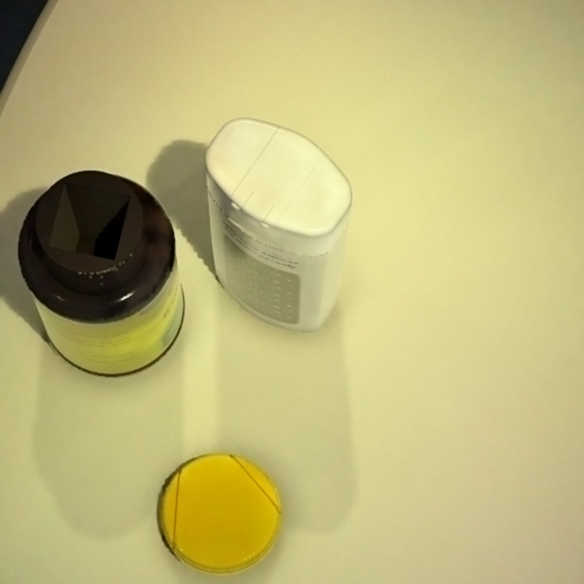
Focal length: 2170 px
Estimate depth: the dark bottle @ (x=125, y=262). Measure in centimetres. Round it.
67
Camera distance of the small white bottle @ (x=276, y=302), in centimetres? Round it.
73
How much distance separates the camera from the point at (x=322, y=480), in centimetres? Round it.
75
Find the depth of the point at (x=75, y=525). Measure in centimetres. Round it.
75
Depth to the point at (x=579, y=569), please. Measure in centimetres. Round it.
74
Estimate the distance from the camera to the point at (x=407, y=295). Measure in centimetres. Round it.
77
